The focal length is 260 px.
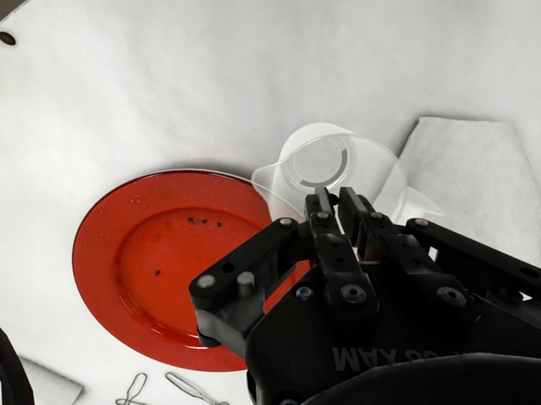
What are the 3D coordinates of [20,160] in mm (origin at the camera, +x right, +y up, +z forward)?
(-233, 39, 243)

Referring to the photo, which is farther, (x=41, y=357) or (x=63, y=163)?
(x=41, y=357)

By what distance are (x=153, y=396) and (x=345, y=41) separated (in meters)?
0.532

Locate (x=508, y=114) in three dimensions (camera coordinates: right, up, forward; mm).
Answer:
(196, 73, 215)

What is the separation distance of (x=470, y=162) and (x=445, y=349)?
0.603ft

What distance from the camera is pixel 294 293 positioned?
0.088 m

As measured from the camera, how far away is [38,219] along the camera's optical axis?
0.271m

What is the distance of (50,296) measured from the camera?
319 mm

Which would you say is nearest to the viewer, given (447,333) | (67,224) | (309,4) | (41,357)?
(447,333)

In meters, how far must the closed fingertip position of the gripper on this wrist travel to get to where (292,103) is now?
0.095

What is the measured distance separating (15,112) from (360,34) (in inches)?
11.44

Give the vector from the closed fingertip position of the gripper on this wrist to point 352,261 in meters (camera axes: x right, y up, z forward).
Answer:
(-0.012, -0.021, -0.082)

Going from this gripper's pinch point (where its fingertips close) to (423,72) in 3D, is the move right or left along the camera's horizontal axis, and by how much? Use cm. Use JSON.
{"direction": "right", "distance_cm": 7.9}

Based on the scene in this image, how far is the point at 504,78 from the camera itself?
20.3 centimetres

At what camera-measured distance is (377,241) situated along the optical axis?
10.5 cm

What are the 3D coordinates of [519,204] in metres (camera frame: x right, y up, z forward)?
(0.190, -0.002, 0.200)

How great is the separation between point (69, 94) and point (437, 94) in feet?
0.987

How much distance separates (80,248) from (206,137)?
16.1 centimetres

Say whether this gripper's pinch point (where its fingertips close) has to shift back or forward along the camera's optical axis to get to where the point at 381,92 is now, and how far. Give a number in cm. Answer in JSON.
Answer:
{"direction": "forward", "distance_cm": 4.0}

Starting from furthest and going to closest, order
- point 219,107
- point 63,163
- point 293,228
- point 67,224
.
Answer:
point 67,224
point 63,163
point 219,107
point 293,228

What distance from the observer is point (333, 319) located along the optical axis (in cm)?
7.0

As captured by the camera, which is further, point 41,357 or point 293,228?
point 41,357

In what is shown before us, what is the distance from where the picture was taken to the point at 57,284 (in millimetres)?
310

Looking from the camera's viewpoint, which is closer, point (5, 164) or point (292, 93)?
point (292, 93)

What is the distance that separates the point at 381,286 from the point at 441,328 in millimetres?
21

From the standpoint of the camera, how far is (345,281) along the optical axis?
0.249ft

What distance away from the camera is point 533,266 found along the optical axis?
0.091 metres
